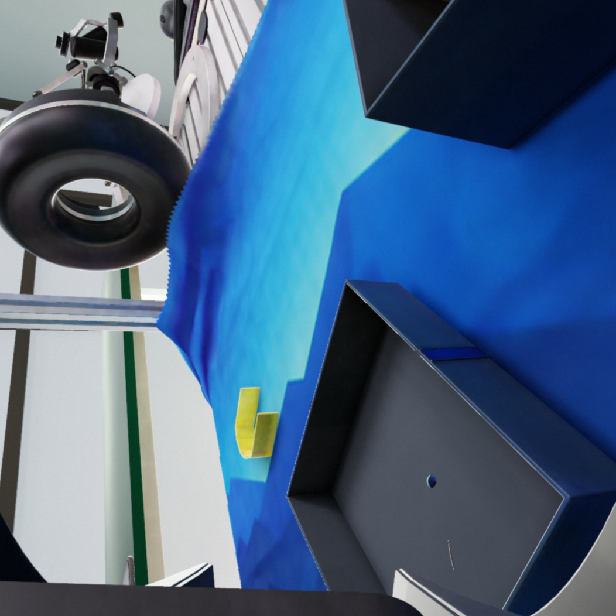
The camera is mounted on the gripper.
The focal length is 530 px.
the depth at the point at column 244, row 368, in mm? 537 mm.
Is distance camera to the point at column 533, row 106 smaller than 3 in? No.
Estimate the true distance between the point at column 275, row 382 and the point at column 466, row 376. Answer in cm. 27 cm.
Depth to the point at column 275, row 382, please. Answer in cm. 46 cm.
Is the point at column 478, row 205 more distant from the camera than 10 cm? Yes.
